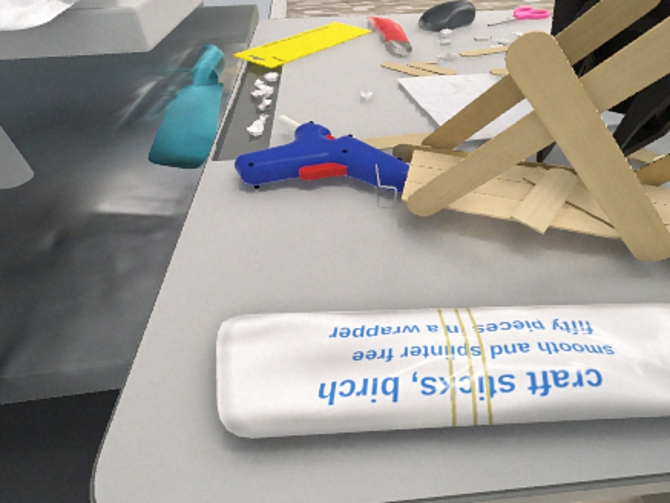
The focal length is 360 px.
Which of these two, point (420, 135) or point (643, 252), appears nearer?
point (643, 252)

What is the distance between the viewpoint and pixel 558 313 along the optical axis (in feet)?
0.52

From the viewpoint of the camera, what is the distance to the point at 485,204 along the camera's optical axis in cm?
21.1

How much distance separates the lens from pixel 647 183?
221mm

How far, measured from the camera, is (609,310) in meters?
0.16

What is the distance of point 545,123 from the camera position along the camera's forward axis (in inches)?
5.92

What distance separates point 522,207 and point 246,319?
16.4 cm

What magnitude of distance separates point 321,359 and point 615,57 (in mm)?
164

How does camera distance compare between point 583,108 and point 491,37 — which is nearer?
point 583,108

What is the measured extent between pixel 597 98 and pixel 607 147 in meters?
0.03

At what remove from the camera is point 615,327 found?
15.3 centimetres

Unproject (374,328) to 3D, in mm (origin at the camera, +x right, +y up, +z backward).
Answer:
(18, -32, -157)

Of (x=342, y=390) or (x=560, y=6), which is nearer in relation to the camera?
(x=342, y=390)

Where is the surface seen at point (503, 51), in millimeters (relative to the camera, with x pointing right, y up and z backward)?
(229, 270, -446)

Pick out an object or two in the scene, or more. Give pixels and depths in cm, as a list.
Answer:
- blue hot glue gun (267, 166): 25.0 cm
- black computer mouse (460, 17): 52.0 cm
- yellow blade packet (296, 51): 47.0 cm
- wooden popsicle stick structure (506, 174): 22.8 cm

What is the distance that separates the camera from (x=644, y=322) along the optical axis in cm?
15.5

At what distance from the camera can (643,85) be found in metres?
0.13

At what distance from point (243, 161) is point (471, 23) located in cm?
51.3
